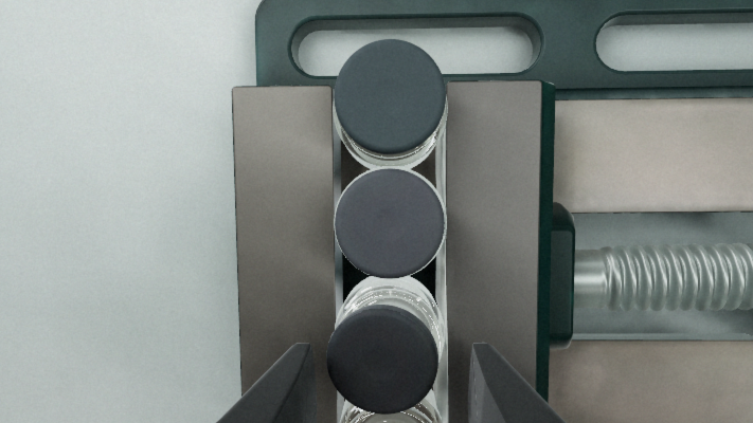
<question>How much reach is still needed along the approach axis to get level with the surface at (x=565, y=35)? (Unit: cm) Return JSON.</question>
<answer>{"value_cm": 7.8}</answer>
<question>Please estimate how far the surface at (x=540, y=337) lies ahead of the gripper tips along its pointing axis. (Unit: cm) Return JSON.</question>
<answer>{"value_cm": 1.7}</answer>
<question>Tell me if the tool tip is pointed at the surface at (x=540, y=337) with no more than 1 cm of miss. Return JSON.</question>
<answer>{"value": false}</answer>
<question>sideways offset the surface at (x=565, y=35) vs gripper
(Unit: cm) Return JSON. Count right as positive.</question>
<answer>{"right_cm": 3.9}</answer>
